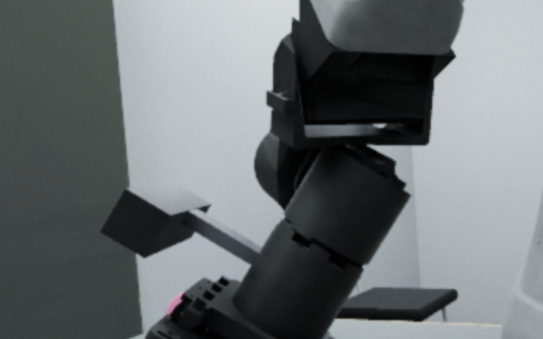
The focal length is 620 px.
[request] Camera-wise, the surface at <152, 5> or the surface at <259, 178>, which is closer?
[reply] surface at <259, 178>
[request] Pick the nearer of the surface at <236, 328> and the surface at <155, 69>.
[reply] surface at <236, 328>
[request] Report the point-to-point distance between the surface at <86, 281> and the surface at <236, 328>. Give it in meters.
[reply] 1.49
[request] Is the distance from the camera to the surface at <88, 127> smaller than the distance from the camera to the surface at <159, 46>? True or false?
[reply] True.
